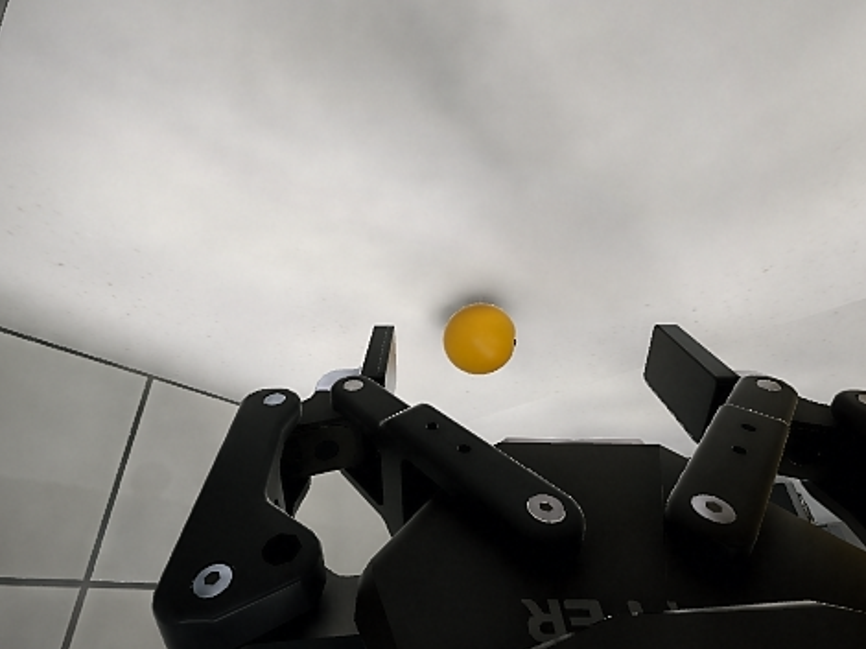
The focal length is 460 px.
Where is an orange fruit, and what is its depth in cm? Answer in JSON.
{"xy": [476, 345], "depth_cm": 35.9}
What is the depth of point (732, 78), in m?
0.231
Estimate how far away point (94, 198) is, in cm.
29.3
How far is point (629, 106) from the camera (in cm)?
24.3
